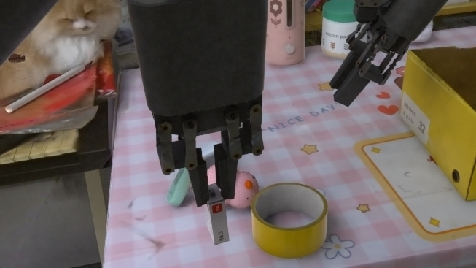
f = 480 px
Set the gripper width for the yellow tape roll at <268, 237>: how wide is it (cm)? Reply in plain English.

To fit around the yellow tape roll at <268, 237>, the fingers should spread 8.5 centimeters.

Estimate how far from the lens the thin white stick at <16, 103> is. Answer in cm. Reply in plain English.

From where the picture was taken, the thin white stick at <16, 103> is about 75.6 centimeters away.

